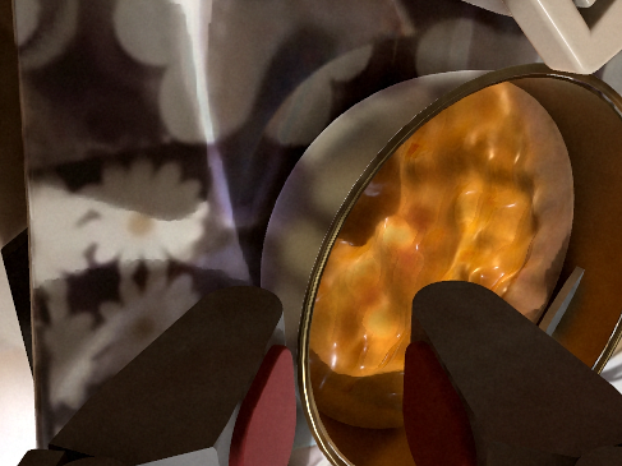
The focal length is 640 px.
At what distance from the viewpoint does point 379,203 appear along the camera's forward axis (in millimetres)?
169

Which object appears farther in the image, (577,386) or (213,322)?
(213,322)

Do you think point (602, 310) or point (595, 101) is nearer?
point (595, 101)

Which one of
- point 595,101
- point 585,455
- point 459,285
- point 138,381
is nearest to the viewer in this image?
point 585,455

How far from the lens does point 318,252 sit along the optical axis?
13.6 centimetres

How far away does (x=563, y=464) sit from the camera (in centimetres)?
9.8

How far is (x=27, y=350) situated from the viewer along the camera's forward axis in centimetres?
46.4

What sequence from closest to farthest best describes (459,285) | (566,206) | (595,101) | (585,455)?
(585,455), (459,285), (595,101), (566,206)

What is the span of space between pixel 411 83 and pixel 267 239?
0.055m

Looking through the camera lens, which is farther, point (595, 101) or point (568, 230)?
point (568, 230)

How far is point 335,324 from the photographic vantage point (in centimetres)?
17.1

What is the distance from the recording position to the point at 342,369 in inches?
7.02

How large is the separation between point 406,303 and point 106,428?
0.092 metres

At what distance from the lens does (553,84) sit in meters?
0.168

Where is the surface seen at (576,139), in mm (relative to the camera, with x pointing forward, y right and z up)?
(193, 81, 29)

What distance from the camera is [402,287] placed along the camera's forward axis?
176 millimetres

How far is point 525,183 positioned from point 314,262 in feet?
0.286

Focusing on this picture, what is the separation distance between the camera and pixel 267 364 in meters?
0.120

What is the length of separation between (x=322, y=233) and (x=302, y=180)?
0.023m

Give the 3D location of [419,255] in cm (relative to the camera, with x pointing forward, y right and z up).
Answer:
(17.3, 3.0, -0.6)

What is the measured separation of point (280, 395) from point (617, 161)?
0.414 ft

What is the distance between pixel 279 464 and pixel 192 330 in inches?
1.29

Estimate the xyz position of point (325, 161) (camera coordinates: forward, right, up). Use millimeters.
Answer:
(154, 3, 17)
